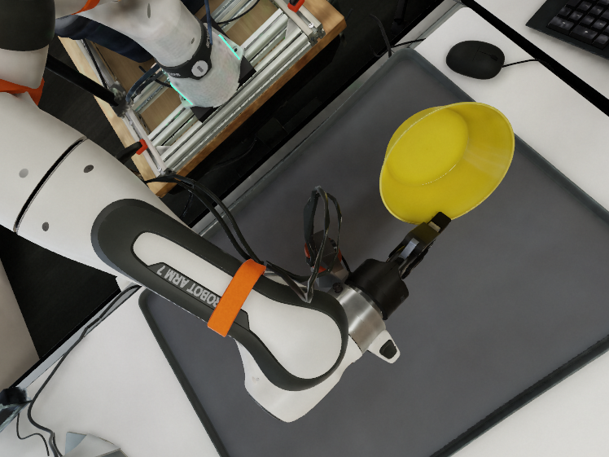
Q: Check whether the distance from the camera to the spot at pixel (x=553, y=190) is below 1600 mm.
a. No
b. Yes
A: b
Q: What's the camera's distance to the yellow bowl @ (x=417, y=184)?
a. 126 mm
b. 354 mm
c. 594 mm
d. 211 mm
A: c
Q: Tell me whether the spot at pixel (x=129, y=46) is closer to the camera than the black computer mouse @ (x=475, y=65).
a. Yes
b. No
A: b
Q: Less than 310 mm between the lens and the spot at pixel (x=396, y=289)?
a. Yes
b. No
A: b
